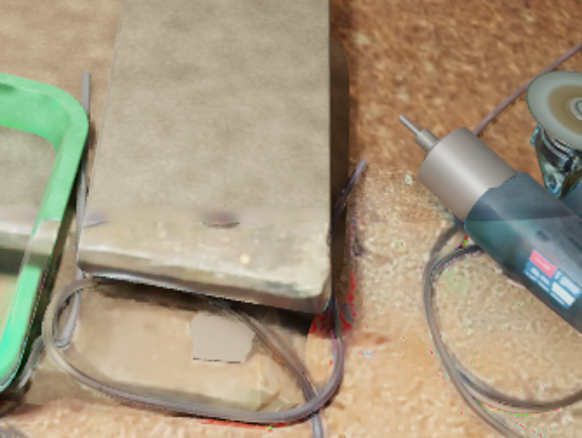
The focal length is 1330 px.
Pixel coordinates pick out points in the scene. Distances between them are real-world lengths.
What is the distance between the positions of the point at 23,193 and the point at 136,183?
0.122 metres

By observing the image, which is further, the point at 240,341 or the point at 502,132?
the point at 502,132

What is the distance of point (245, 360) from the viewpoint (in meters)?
0.823

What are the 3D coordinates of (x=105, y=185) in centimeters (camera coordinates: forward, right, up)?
(77.3, -10.8, 2.0)

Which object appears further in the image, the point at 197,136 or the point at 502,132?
the point at 502,132

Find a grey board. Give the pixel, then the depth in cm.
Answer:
(197, 46), 87.9 cm

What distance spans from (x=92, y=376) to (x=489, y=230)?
32.4cm

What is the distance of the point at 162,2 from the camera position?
2.960 ft

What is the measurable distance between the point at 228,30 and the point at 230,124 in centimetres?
9.4

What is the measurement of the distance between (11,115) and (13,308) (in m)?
0.186

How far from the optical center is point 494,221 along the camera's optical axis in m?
0.957

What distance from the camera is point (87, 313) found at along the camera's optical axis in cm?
81.8

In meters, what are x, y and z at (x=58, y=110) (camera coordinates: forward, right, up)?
(0.892, -0.157, 0.073)

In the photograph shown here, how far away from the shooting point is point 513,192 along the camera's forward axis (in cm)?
96.3

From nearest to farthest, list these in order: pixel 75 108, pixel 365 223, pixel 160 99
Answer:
pixel 160 99 → pixel 75 108 → pixel 365 223

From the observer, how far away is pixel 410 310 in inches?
36.76

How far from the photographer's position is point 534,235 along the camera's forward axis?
94.5 centimetres

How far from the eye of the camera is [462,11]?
3.906 feet
